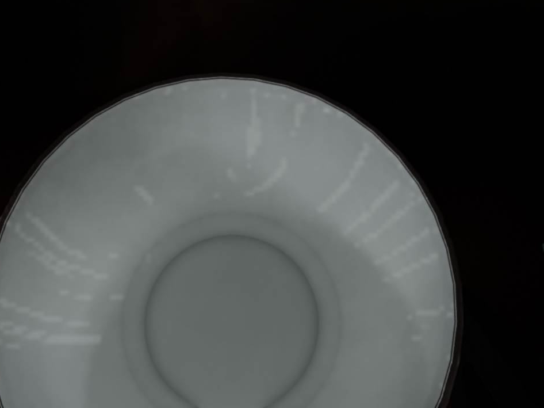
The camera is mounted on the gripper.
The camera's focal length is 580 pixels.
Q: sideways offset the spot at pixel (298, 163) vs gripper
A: right by 1.7 centimeters
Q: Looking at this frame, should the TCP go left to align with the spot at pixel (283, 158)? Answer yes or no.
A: no
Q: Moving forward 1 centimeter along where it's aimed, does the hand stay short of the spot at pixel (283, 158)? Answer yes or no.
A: yes
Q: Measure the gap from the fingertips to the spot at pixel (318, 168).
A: 3.7 centimeters
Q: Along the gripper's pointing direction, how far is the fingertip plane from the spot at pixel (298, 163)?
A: 2.3 centimeters
